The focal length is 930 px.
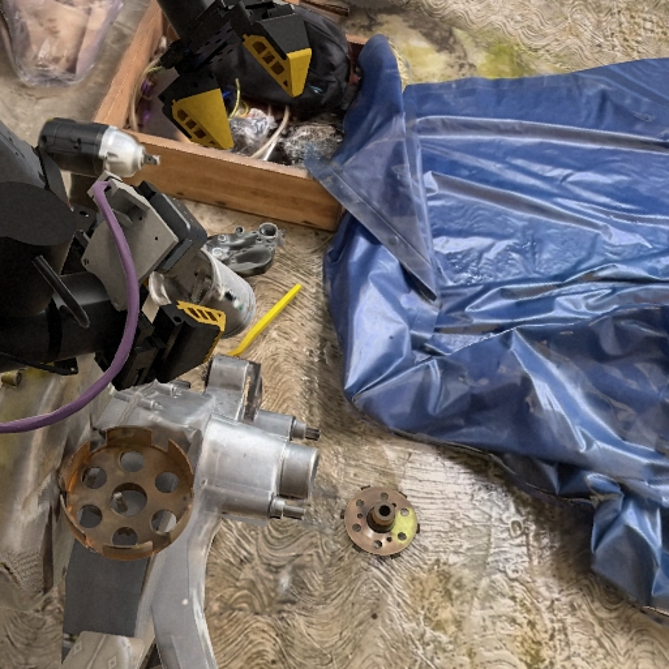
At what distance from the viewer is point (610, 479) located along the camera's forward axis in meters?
1.174

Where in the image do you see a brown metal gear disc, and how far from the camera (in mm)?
(374,509), 1175 mm

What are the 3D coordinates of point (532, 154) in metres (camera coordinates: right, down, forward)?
(0.336, -0.305, 1.619)

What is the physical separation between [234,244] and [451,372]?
1.219ft

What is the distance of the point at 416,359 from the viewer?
1.311 meters

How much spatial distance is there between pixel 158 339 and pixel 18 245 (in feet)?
0.491

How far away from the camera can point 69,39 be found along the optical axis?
5.000 ft

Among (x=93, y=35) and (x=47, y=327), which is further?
(x=93, y=35)

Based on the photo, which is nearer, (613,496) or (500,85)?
(613,496)

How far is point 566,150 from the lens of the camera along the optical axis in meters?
1.634

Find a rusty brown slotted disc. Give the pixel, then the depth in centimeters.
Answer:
[103, 458], 76.0 centimeters

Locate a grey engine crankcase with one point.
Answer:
[110, 644]

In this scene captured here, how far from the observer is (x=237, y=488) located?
2.944 feet

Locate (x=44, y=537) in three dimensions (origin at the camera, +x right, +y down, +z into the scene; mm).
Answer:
(-227, 160, 717)

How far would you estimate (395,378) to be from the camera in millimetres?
1244

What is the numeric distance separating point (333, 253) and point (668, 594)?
67.1cm

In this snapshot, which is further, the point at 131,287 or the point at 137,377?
the point at 137,377

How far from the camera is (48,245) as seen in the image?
0.526 meters

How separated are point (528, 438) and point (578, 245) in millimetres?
437

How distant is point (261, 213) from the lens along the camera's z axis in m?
1.464
